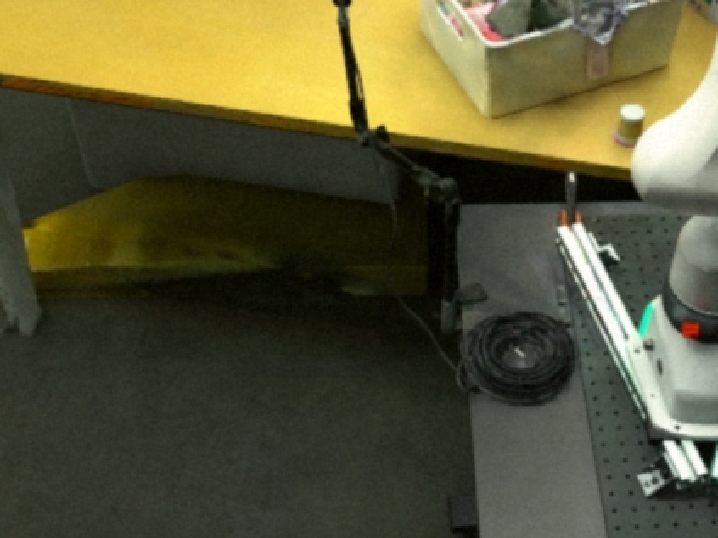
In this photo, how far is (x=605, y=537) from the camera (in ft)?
5.165

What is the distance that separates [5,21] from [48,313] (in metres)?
0.756

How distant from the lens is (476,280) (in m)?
1.861

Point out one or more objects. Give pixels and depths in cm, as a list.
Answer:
- white plastic bin (511, 80): 203.5 cm

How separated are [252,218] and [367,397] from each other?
1.664ft

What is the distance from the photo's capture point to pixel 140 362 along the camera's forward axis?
2.727 meters

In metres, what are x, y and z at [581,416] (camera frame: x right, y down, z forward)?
(0.302, 0.201, 1.697)

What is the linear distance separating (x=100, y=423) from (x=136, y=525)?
0.849 feet

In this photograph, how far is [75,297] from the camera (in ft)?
9.354

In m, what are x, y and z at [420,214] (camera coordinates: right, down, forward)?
(0.138, -0.121, 2.860)

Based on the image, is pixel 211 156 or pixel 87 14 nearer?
pixel 87 14

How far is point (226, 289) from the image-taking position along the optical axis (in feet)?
9.248

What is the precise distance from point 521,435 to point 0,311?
1519mm

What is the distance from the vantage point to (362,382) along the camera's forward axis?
2.671 m

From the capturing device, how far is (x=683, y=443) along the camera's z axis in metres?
1.599

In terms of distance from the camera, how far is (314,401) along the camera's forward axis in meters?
2.643
